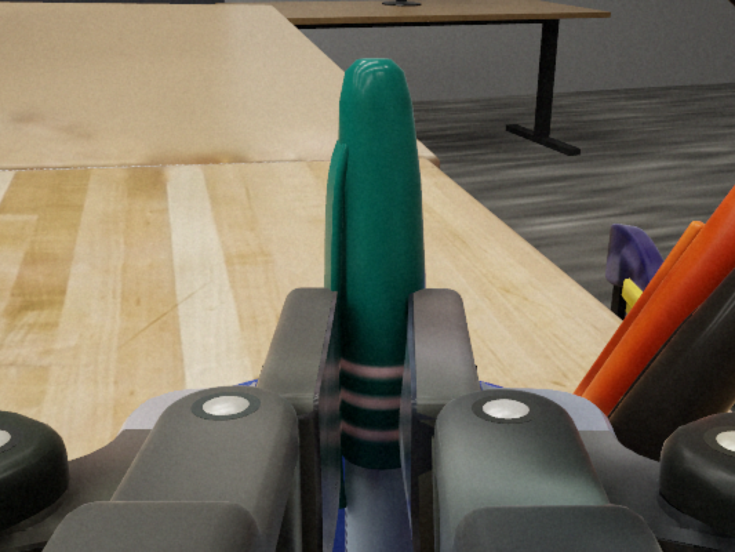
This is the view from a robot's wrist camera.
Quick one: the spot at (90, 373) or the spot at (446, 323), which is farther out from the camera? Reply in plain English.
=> The spot at (90, 373) is the farther one.
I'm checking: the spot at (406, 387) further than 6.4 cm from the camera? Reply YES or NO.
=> YES
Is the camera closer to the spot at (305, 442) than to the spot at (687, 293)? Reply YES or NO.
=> YES
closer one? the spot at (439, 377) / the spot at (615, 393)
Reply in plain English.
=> The spot at (439, 377) is closer.
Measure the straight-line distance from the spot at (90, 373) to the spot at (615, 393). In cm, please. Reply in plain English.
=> I get 28.8 cm.
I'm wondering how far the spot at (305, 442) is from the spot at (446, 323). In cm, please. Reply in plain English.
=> I'd say 2.6 cm.
